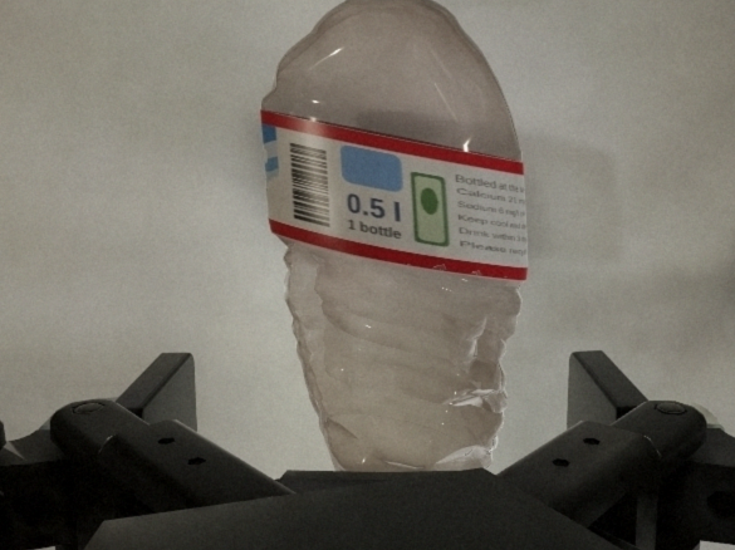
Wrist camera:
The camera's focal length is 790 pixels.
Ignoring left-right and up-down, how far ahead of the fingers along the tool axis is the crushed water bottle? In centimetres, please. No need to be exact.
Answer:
4 cm.
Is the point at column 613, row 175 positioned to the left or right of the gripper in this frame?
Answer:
Right.
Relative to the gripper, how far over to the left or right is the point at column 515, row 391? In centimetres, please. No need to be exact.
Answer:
Right by 5 cm.
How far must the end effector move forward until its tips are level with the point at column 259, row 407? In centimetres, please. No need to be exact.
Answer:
9 cm.
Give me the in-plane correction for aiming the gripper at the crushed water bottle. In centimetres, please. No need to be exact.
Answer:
Right by 1 cm, then up by 4 cm.
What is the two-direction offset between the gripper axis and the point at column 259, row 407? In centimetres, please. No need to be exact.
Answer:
Left by 5 cm, then down by 4 cm.
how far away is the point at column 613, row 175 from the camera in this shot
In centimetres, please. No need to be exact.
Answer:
28 cm.
